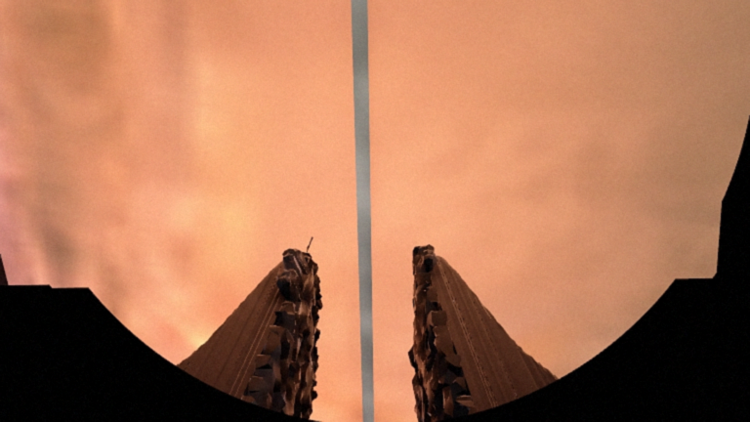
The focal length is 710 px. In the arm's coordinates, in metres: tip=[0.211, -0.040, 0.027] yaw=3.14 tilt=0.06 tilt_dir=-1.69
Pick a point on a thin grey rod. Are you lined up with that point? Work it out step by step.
Thin grey rod: pixel (363, 72)
Spot straight below the gripper: (364, 218)
Offset right in the image ≈ 0.000 m
Offset up in the image ≈ 0.028 m
Image right, in the arm's axes = (cos(yaw), sin(yaw)) = (cos(3.14), sin(3.14)) = (-1.000, 0.002)
Image up, in the arm's axes = (-sin(yaw), cos(yaw)) = (-0.002, -1.000)
Move = offset right × image right + offset up × image up = 0.000 × (-1.000, 0.002) + 0.028 × (-0.002, -1.000) = (0.000, -0.028) m
Goal = tip + move = (0.211, -0.040) + (0.000, -0.028) = (0.211, -0.068) m
Length of the move = √(0.000² + (-0.028)²) = 0.028 m
Lined up (within 0.02 m)? 0.028 ≥ 0.02, so no
